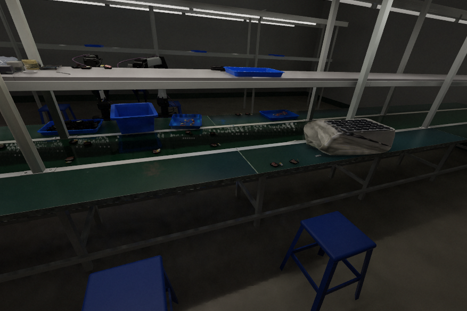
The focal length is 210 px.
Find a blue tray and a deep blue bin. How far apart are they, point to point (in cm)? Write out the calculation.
Blue tray: at (276, 73), depth ≈ 127.6 cm
Deep blue bin: at (137, 113), depth ≈ 174.7 cm
Difference in the image plane ≈ 106.6 cm
Depth difference = 174.7 - 127.6 = 47.1 cm
Straight-line distance = sqrt(difference in the image plane^2 + depth difference^2) = sqrt(106.6^2 + 47.1^2) = 116.5 cm
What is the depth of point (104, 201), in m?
0.890
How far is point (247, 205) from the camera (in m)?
2.058
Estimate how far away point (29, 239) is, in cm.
158.2
